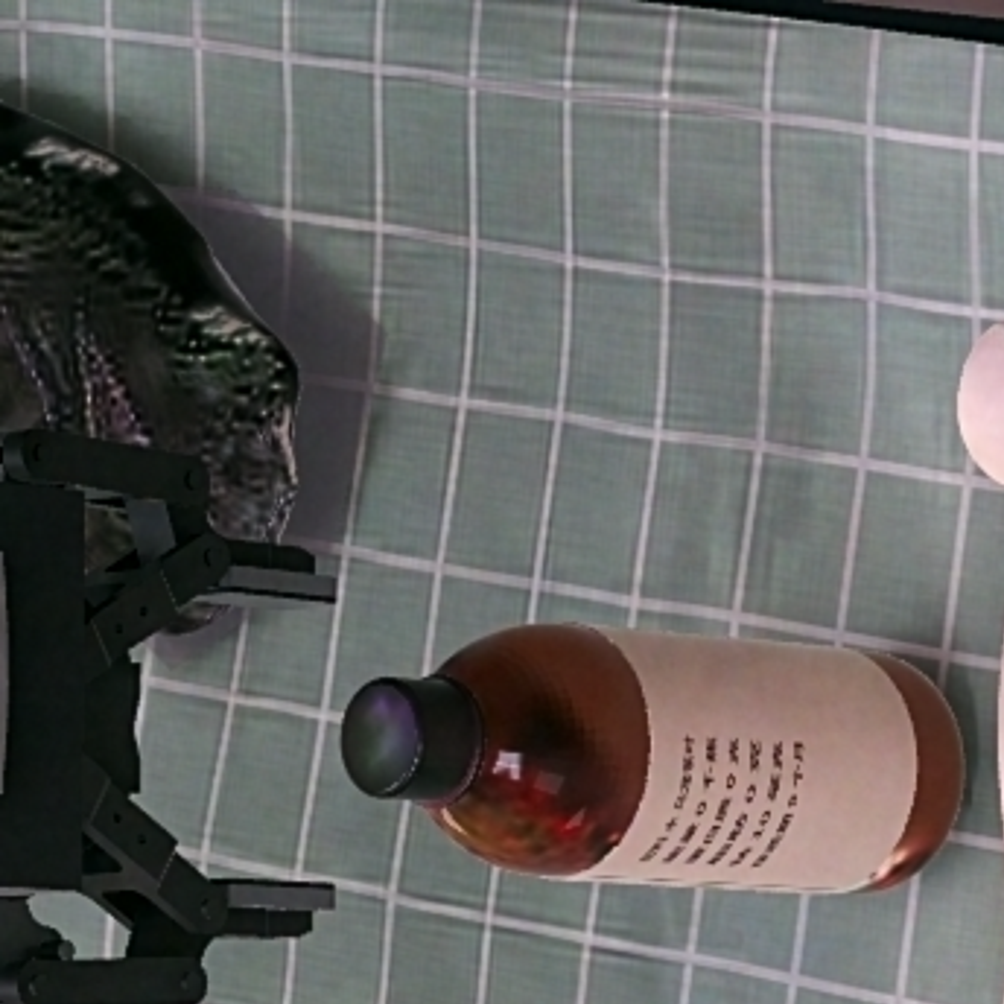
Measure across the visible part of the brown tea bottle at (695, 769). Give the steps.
Actual size: about 6.5 cm
Opposite edges: (686, 887), (707, 636)
Apparent size = sqrt((707 - 686)^2 + (887 - 636)^2) = 252 px
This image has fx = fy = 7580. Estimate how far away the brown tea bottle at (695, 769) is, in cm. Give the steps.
Distance from the camera = focal length * actual size / apparent size = 7580 * 6.5 / 252 = 195.5 cm
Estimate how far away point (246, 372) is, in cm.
215.0
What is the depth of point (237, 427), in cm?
214.7
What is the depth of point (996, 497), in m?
2.001
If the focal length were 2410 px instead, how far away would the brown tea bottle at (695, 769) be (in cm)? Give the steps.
Distance from the camera = focal length * actual size / apparent size = 2410 * 6.5 / 252 = 62.2 cm
